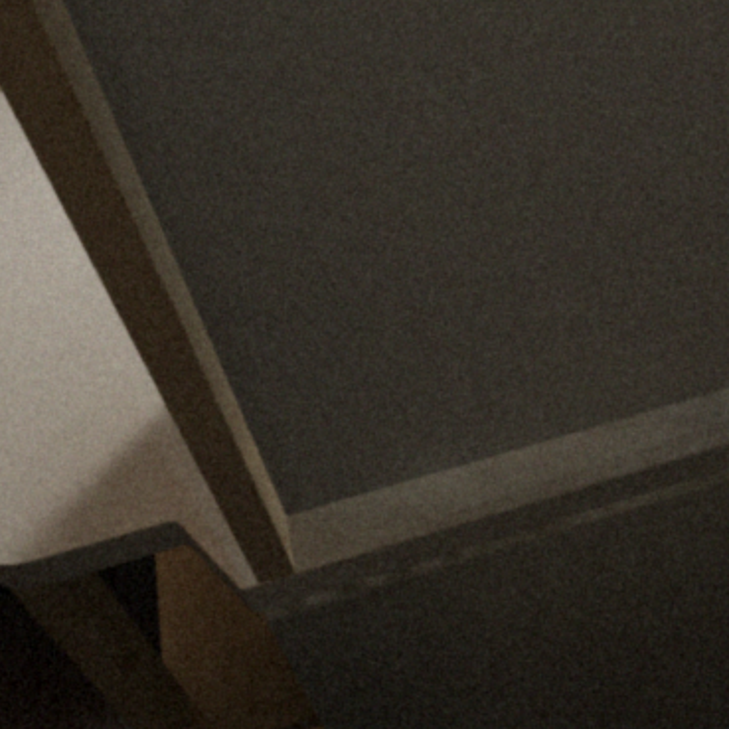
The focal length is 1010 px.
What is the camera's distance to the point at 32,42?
0.536 feet

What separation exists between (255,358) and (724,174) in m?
0.121

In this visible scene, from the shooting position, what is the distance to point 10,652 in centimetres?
93.9

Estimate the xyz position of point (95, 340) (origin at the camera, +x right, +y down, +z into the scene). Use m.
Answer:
(-0.089, -0.008, 0.358)

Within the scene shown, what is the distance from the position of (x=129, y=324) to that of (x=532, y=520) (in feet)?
0.439

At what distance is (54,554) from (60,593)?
0.169 ft

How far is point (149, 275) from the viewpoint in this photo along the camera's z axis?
199 mm

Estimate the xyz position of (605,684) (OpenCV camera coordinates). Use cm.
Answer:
(9.0, 11.9, 36.9)

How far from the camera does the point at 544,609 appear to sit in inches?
12.50

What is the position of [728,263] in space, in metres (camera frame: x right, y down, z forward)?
(0.096, -0.027, 0.255)

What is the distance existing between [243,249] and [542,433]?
11.1 centimetres

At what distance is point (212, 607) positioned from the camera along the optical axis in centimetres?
49.8

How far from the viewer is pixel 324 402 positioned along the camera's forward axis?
26.4cm

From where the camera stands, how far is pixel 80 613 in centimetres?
36.1

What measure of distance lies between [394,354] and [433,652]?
0.378 feet

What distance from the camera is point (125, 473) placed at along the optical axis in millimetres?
317

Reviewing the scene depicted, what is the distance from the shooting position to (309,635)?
0.297 meters
